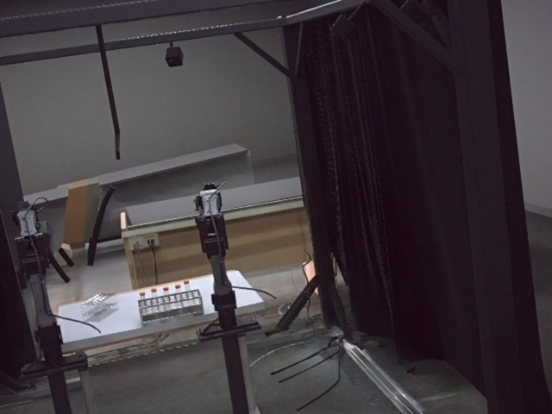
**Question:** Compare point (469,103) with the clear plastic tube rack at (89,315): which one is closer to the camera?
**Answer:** point (469,103)

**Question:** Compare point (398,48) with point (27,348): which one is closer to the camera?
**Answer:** point (398,48)

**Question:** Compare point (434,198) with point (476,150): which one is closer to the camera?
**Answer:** point (476,150)

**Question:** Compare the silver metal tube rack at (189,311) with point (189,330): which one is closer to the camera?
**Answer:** silver metal tube rack at (189,311)

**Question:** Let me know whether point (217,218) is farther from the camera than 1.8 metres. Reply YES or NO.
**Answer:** YES.

